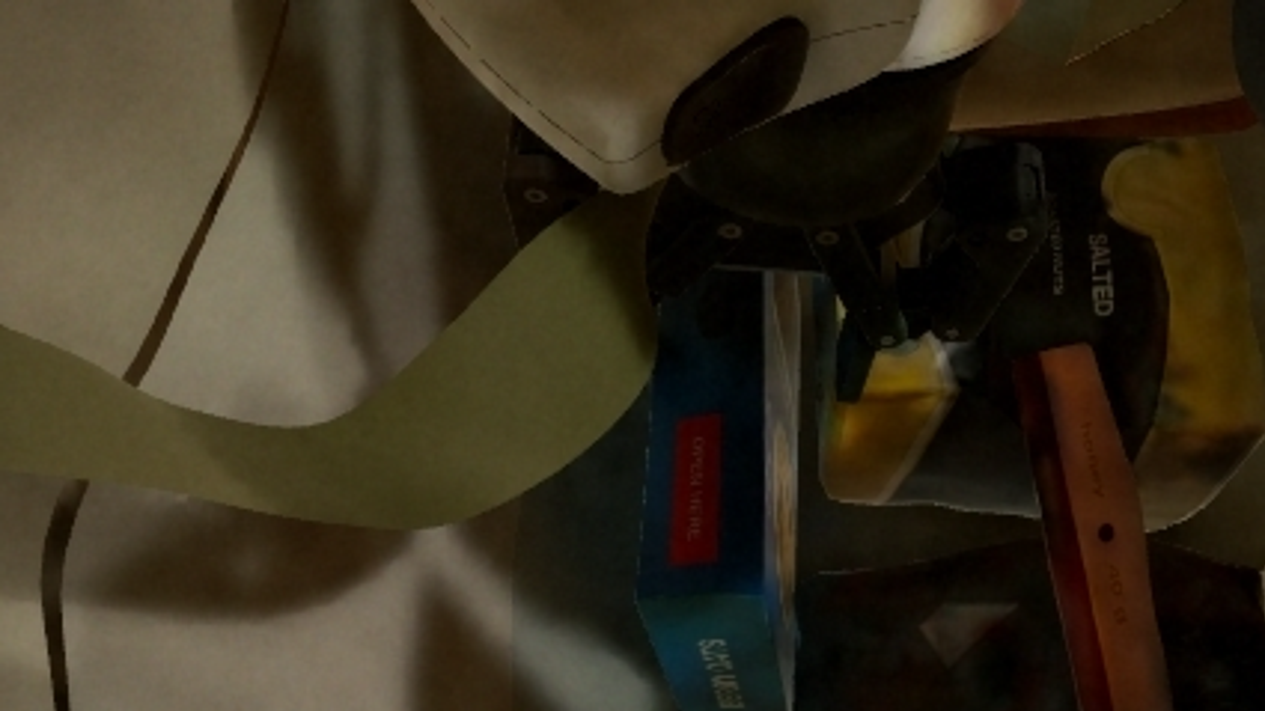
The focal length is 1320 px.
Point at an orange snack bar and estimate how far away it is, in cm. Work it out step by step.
Position in the image: (1117, 605)
Edges: (1048, 553), (1145, 533)
Apparent size = √((1145 - 1048)² + (553 - 533)²) = 99 px
Real size ≈ 3.2 cm
Depth = focal length · real size / apparent size = 1320 · 3.2 / 99 = 42.7 cm
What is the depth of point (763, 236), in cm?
34.9
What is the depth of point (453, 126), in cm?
36.3
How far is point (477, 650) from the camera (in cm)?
35.1
